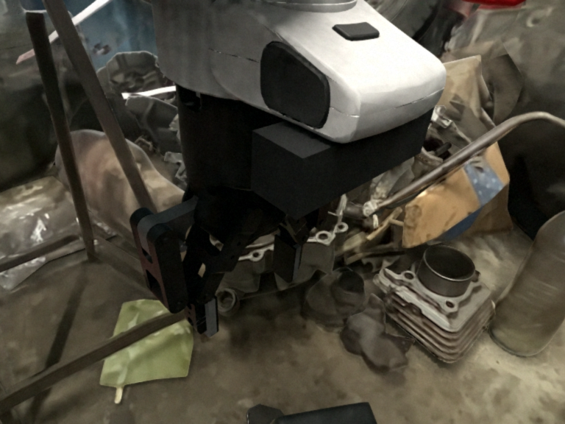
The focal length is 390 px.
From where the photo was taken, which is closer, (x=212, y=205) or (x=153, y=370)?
(x=212, y=205)

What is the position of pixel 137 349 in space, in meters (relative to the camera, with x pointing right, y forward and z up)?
(-0.188, 0.521, -0.179)

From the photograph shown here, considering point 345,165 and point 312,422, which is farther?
point 312,422

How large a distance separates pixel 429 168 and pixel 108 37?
2.737 ft

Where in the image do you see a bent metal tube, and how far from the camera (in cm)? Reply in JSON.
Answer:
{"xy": [430, 177], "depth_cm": 51.0}

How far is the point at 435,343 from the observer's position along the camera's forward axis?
50.6 cm

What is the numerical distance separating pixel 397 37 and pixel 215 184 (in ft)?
0.344

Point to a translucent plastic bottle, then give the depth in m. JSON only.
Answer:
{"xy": [561, 259], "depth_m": 0.439}

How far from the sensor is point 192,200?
0.210 metres

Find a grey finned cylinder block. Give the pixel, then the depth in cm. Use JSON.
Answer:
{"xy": [459, 317], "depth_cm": 51.6}

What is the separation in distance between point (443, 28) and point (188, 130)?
0.911 metres

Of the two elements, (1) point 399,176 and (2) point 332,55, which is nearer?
(2) point 332,55

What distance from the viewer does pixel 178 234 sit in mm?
205

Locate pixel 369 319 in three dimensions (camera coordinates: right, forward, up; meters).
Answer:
(0.130, 0.565, -0.160)

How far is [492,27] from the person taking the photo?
0.704 meters

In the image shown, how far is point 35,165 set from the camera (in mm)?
801

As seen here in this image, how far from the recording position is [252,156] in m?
0.143

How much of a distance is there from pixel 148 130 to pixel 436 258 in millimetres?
478

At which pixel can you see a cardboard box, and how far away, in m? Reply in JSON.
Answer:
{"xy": [451, 197], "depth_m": 0.544}

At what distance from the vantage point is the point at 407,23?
0.760 meters

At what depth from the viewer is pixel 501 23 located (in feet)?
2.243
